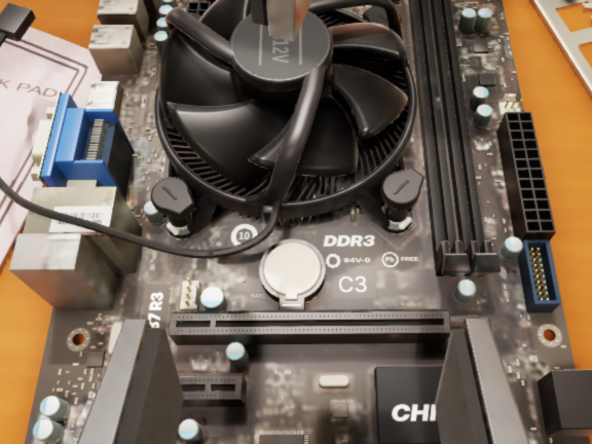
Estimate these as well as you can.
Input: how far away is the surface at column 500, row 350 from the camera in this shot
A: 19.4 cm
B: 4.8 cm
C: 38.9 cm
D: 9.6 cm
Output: A
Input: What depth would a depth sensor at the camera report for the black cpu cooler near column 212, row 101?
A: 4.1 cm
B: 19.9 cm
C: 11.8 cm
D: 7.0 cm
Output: B
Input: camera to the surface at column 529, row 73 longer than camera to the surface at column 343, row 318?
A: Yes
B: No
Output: A
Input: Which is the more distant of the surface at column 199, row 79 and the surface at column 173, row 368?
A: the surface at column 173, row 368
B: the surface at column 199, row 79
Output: B
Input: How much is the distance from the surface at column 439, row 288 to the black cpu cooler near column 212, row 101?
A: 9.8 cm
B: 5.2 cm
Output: A
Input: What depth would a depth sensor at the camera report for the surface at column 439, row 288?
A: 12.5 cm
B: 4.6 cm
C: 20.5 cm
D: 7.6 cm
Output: C
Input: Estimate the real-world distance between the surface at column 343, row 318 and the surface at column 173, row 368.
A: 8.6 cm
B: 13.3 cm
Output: A
